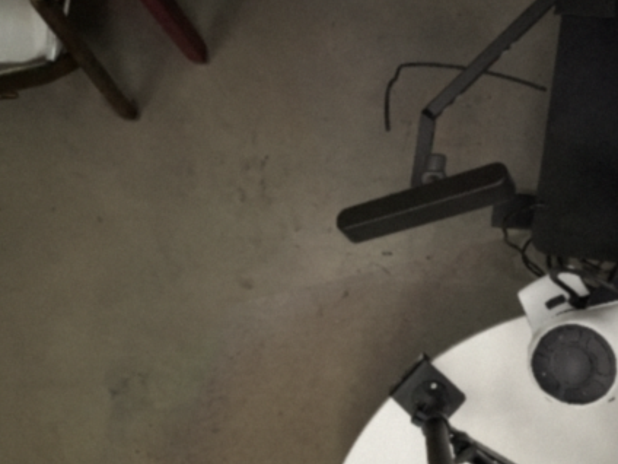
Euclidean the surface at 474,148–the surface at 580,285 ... 1.10 m
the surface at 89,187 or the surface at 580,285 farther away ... The surface at 89,187
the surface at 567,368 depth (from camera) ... 0.71 m
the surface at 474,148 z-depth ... 1.92 m
